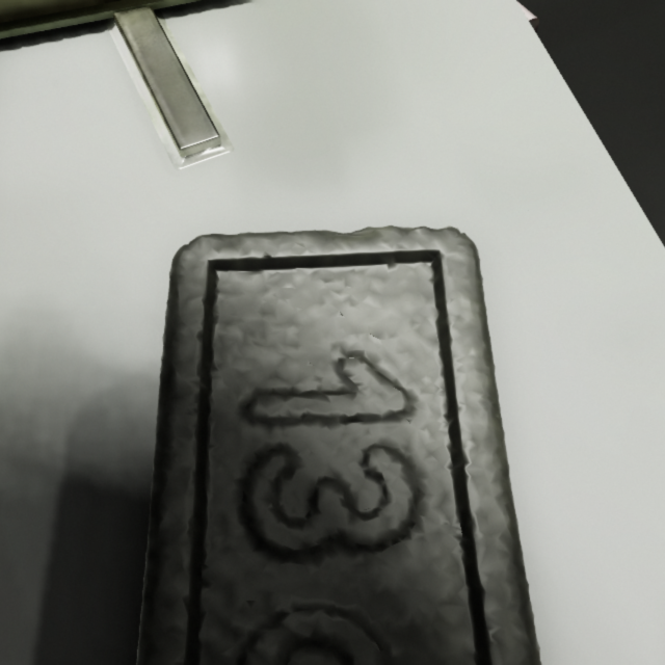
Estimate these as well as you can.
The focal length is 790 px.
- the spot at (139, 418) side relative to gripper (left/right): left
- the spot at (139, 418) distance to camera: 14.4 centimetres
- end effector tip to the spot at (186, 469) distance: 2.7 centimetres
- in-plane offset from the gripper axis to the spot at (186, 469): 1.8 centimetres to the left, 1.9 centimetres up
